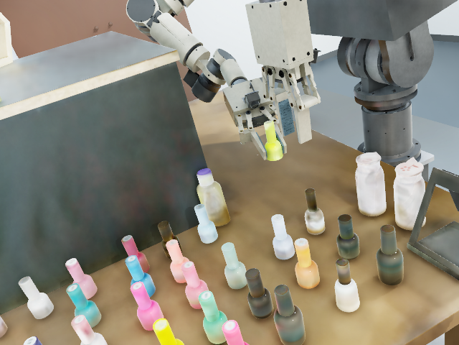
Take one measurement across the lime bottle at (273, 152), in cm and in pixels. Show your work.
Physical size ~ 3.1 cm
Opposite edges: (272, 143), (275, 160)
Size in the image = sqrt((275 - 272)**2 + (160 - 143)**2) = 17 px
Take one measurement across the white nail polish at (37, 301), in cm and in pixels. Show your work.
Physical size ~ 7.0 cm
Opposite edges: (22, 278), (47, 316)
Size in the image = sqrt((47 - 22)**2 + (316 - 278)**2) = 45 px
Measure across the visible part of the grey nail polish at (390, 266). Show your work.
Physical size ~ 3.1 cm
Opposite edges: (377, 266), (403, 266)
Size in the image = 403 - 377 = 26 px
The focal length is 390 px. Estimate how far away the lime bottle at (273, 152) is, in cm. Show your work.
Depth = focal length * physical size / size in the image = 390 * 3.1 / 17 = 71.1 cm
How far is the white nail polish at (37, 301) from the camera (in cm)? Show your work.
Depth = focal length * physical size / size in the image = 390 * 7.0 / 45 = 60.7 cm
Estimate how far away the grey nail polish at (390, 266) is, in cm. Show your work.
Depth = focal length * physical size / size in the image = 390 * 3.1 / 26 = 46.5 cm
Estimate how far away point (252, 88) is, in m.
0.78
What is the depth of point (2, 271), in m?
0.61
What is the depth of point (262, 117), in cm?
75.3
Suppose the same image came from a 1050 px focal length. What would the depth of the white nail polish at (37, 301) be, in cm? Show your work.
Depth = focal length * physical size / size in the image = 1050 * 7.0 / 45 = 163.3 cm
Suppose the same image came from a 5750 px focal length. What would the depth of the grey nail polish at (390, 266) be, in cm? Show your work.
Depth = focal length * physical size / size in the image = 5750 * 3.1 / 26 = 685.6 cm
